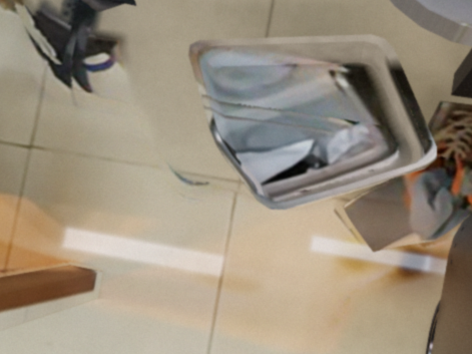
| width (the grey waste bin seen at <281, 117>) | 24.7 centimeters |
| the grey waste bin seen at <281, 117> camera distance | 73.3 centimeters |
